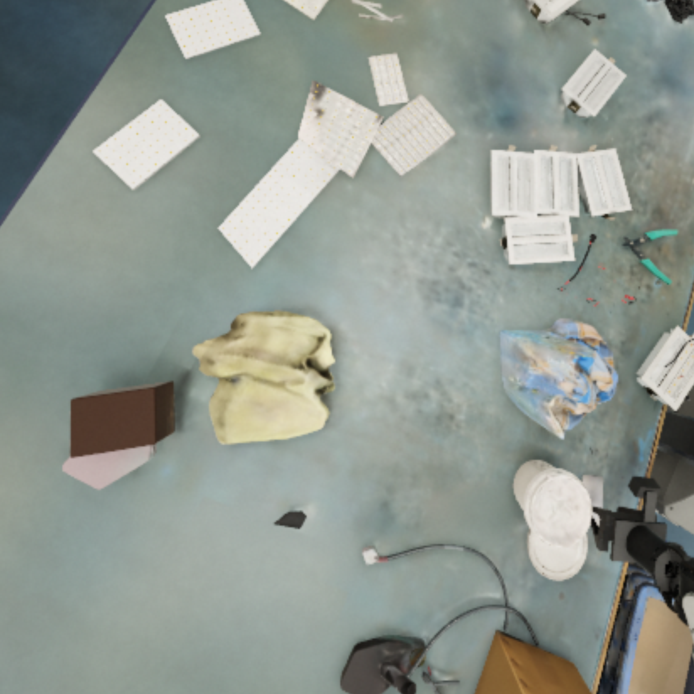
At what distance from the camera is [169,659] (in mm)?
897

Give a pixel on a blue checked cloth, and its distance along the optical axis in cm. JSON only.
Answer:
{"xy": [580, 378], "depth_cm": 66.5}

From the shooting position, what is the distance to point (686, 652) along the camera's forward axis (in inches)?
43.23

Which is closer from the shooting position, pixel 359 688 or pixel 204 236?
pixel 204 236

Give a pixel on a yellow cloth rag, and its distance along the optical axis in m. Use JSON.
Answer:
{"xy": [261, 396], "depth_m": 0.807}

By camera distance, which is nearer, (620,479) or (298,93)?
(298,93)

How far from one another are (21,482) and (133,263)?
414 millimetres

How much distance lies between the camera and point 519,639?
0.86 m

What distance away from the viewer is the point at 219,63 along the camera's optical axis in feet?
2.52

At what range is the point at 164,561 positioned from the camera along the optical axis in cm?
88.1

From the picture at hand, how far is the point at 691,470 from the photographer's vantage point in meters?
1.22

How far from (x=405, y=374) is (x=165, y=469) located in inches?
18.52

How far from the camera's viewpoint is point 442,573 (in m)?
0.86

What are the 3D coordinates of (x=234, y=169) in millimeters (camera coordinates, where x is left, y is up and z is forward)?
(230, 398, 792)

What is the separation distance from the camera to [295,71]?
0.76m

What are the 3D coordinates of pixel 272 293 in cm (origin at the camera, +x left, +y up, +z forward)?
(14.0, 13.5, 81.7)

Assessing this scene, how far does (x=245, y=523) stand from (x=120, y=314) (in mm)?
461

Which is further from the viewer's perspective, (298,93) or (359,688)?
(359,688)

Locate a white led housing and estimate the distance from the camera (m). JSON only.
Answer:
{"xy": [669, 378], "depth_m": 0.747}

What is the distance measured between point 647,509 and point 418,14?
1136 millimetres
